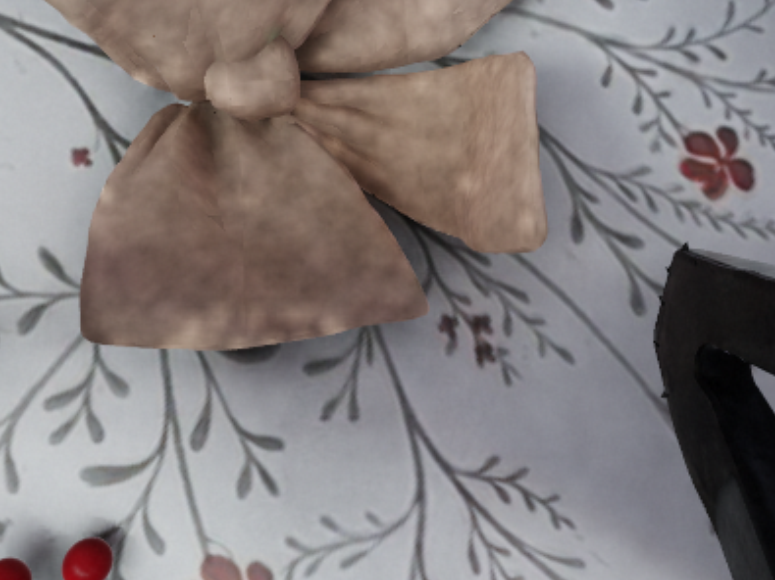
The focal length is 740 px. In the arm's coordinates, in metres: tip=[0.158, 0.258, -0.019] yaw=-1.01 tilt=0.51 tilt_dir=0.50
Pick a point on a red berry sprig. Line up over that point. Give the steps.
Red berry sprig: at (85, 553)
Spot straight below the gripper: (325, 299)
Offset right in the picture ≈ -0.042 m
Offset up in the picture ≈ -0.044 m
Picture right, in the arm's axes = (cos(yaw), sin(yaw)) = (cos(-1.01), sin(-1.01)) = (0.532, -0.847)
Picture up, in the arm's axes = (-sin(yaw), cos(yaw)) = (0.847, 0.532)
Move = offset right · picture right + offset up · picture up = -0.042 · (0.532, -0.847) + (-0.044) · (0.847, 0.532) = (-0.060, 0.012) m
Target = tip + move = (0.158, 0.258) + (-0.060, 0.012) = (0.098, 0.270) m
Length of the move = √((-0.060)² + 0.012²) = 0.061 m
Lined up before the move (within 0.02 m)? 0.061 ≥ 0.02, so no
